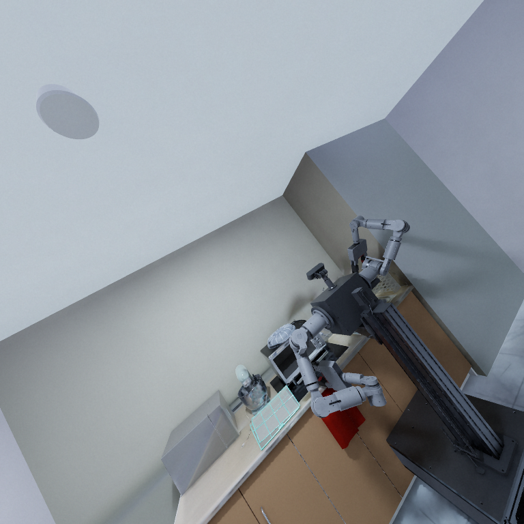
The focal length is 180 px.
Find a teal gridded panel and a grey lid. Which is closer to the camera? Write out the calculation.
Teal gridded panel: at (264, 424), depth ≈ 113.3 cm
Grey lid: at (283, 333), depth ≈ 152.0 cm
Compare the depths: 113.3 < 152.0
Closer to the camera: teal gridded panel
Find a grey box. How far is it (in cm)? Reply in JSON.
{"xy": [178, 455], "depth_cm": 117.2}
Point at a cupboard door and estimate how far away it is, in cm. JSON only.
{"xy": [289, 479], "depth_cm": 104.3}
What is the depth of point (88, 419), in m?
1.36
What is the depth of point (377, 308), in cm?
98.1
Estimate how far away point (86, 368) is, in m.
1.45
